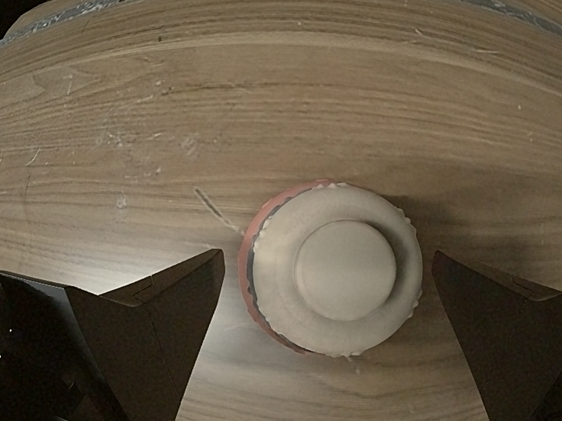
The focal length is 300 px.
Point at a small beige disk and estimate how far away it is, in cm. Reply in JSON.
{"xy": [347, 249], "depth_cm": 7.4}
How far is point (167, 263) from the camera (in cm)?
15.3
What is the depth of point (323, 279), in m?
0.072
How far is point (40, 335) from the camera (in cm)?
4.2
